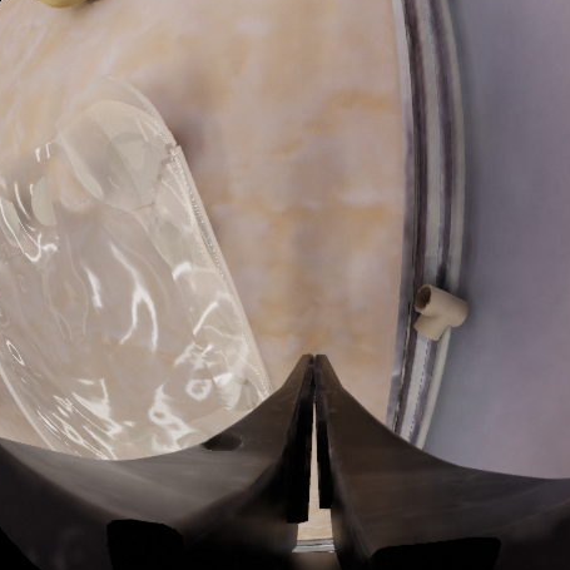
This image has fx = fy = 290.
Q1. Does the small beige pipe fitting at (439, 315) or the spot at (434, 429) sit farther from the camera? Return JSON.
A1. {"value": "spot at (434, 429)"}

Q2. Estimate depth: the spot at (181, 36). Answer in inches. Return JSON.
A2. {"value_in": 3.6}

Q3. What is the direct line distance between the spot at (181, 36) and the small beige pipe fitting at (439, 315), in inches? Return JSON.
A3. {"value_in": 8.3}

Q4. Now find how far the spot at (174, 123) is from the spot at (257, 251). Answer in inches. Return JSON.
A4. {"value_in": 2.8}

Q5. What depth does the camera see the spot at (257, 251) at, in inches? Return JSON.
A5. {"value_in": 4.9}

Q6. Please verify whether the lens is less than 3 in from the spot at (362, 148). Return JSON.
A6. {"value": false}

